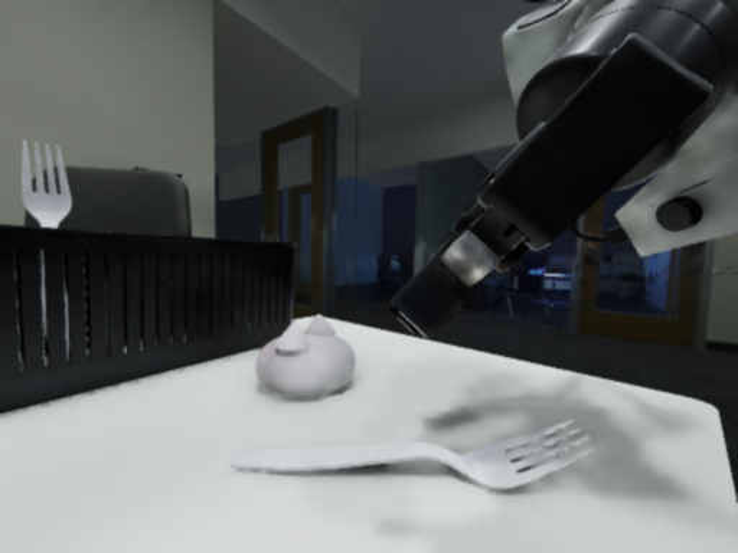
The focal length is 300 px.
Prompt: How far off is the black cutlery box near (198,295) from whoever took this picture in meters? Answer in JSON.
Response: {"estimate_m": 0.259}

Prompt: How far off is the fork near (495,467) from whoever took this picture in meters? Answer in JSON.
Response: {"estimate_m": 0.136}

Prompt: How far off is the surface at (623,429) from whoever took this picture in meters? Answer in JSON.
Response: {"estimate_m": 0.176}

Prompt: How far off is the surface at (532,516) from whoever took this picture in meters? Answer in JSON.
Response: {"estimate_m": 0.115}

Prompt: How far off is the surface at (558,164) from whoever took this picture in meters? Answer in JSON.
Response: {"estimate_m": 0.090}

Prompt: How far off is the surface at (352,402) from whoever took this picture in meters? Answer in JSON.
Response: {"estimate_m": 0.202}

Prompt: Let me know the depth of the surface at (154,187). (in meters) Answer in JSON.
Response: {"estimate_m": 0.898}

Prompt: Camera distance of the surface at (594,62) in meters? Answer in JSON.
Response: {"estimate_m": 0.122}

